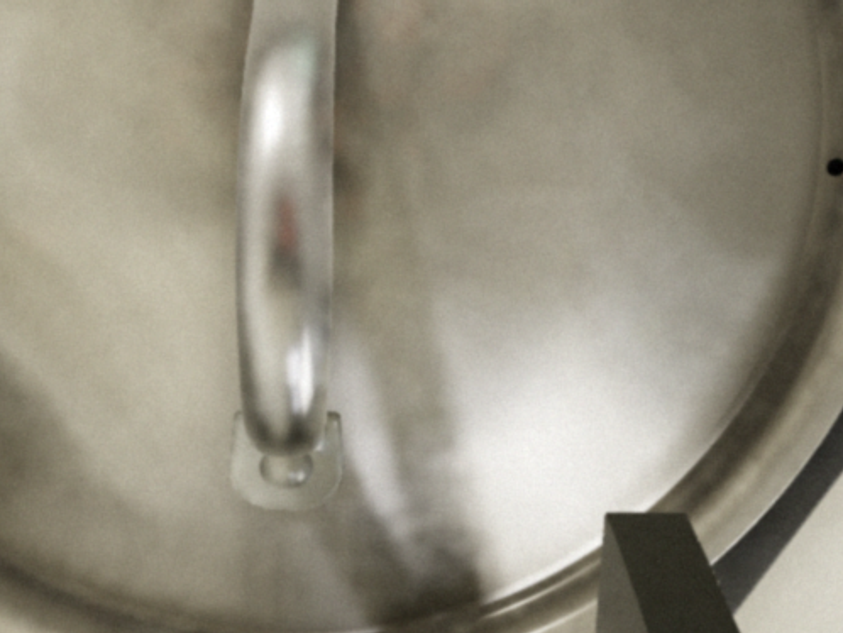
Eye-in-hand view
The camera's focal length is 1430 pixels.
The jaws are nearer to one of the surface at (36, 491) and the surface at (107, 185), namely the surface at (107, 185).
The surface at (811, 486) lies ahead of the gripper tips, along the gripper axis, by five inches.
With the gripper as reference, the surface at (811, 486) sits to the right.
